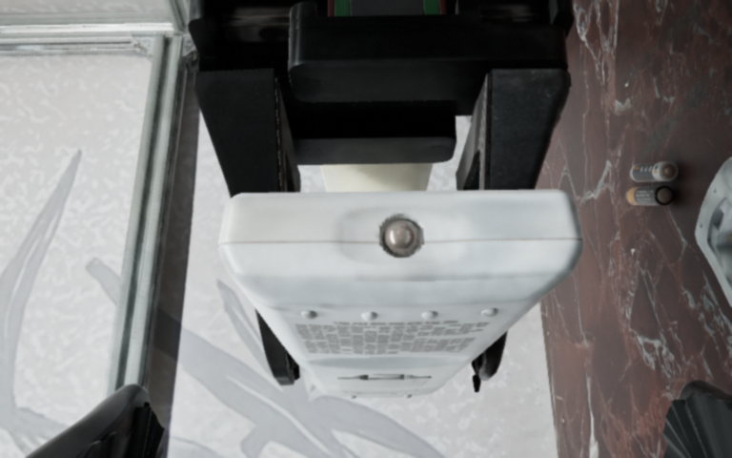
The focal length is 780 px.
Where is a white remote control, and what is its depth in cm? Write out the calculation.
Pixel: (306, 274)
Opposite edges: (246, 296), (549, 292)
Apparent span = √((549 − 246)² + (296 − 292)²) = 303 px
Actual span ≈ 4.1 cm
Distance from the camera = focal length × actual span / apparent span = 780 × 4.1 / 303 = 10.6 cm
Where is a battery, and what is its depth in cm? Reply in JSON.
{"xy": [664, 193], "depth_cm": 40.6}
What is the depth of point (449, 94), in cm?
21.1
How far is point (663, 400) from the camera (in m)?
0.424
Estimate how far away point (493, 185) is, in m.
0.195
